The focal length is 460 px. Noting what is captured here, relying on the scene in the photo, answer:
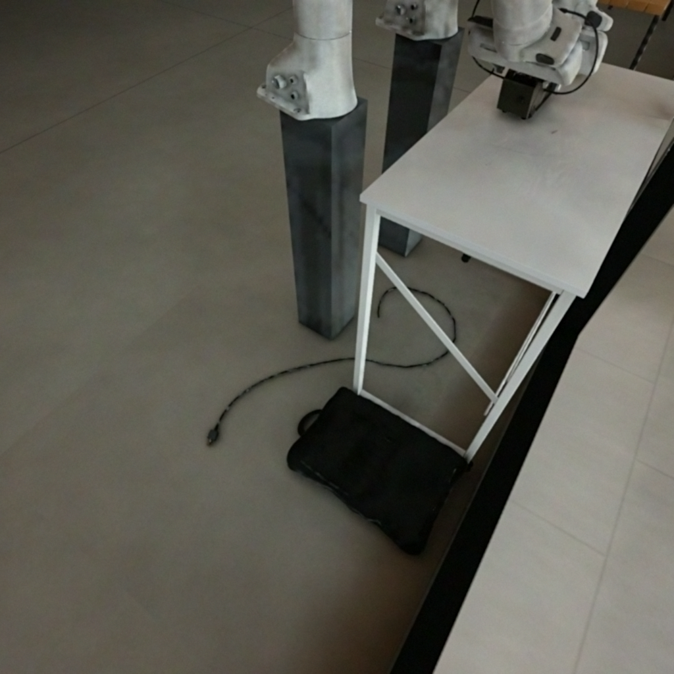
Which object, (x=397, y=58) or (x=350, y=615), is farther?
(x=397, y=58)

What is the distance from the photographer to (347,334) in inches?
61.72

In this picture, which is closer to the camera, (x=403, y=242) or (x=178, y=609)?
(x=178, y=609)

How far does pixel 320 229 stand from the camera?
118.6cm

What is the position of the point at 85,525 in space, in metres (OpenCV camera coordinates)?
(-0.654, 0.490, 1.186)

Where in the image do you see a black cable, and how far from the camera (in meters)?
(214, 436), 1.318 meters

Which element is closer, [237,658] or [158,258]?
[237,658]

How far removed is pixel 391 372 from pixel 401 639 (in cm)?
72.1

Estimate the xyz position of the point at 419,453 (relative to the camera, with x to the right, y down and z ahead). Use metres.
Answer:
(0.222, 0.314, 1.226)

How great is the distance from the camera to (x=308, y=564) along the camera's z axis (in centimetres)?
113.6

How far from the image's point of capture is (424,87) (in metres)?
1.295

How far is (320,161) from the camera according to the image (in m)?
1.027

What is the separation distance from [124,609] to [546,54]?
1.421 meters

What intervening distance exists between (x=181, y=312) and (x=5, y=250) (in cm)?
81.7

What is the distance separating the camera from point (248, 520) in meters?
1.198

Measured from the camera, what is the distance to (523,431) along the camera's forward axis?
4.022 feet

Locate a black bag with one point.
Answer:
(352, 451)

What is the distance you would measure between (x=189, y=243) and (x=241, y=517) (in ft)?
3.658

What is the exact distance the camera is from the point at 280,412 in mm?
1387
